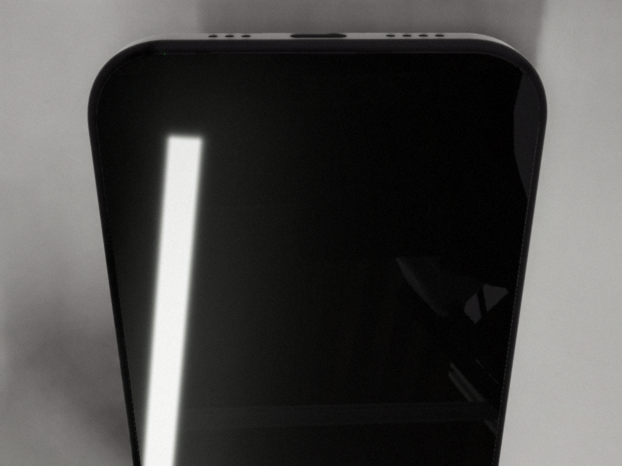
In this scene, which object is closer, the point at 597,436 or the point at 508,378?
the point at 508,378

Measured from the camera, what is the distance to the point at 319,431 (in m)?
0.139

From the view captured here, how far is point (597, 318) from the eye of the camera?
0.176 m

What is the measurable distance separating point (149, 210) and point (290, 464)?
0.058m

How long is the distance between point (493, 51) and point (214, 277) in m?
0.058

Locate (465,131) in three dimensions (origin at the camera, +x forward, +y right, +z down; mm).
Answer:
(115, 24, -16)

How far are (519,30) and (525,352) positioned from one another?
8.1 cm

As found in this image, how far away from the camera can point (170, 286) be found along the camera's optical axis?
0.411 ft

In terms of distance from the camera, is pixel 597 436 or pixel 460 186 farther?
pixel 597 436

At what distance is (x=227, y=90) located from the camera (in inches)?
4.38

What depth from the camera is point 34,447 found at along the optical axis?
9.59 inches

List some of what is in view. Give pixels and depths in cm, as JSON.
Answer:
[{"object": "black phone", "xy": [396, 259], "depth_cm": 12.4}]

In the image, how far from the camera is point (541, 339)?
182 millimetres

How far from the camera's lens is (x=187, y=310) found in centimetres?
12.7

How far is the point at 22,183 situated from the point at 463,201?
4.91 inches

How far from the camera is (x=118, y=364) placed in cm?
21.7

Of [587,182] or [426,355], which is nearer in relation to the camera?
[426,355]

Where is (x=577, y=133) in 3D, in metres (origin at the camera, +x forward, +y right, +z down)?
(0.156, 0.057, -0.021)
